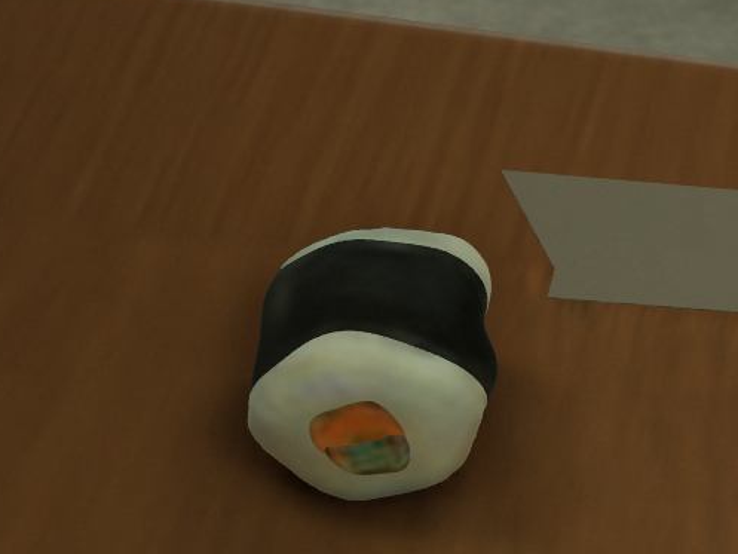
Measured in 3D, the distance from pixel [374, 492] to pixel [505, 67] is 4 inches.
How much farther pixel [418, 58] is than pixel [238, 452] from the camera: 3 inches.
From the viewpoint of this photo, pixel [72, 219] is 19 inches away.
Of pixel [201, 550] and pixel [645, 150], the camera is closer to pixel [201, 550].
